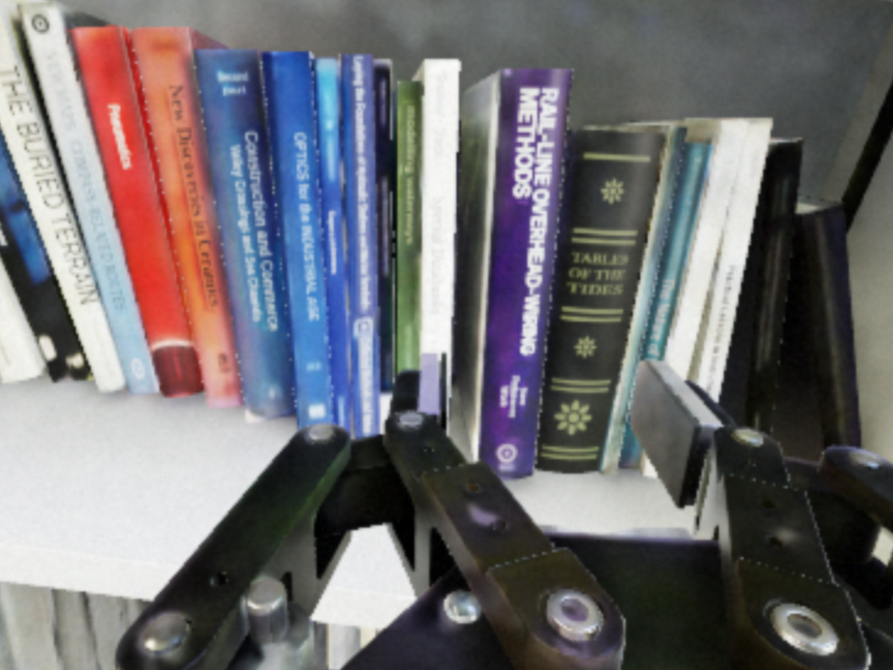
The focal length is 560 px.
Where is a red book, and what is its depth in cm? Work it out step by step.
Pixel: (106, 60)
Endpoints: (97, 27), (189, 394)
Apparent size = √((189 − 97)² + (394 − 27)²) = 378 px
Actual size ≈ 22.5 cm
Depth = focal length × actual size / apparent size = 560 × 22.5 / 378 = 33.3 cm
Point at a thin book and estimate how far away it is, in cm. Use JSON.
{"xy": [666, 192], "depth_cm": 33.2}
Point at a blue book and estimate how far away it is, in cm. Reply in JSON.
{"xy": [298, 185], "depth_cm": 31.3}
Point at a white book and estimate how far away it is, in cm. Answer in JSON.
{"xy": [440, 146], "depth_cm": 31.1}
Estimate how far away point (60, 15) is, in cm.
30.7
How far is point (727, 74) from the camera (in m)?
0.475
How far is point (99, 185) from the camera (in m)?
0.336
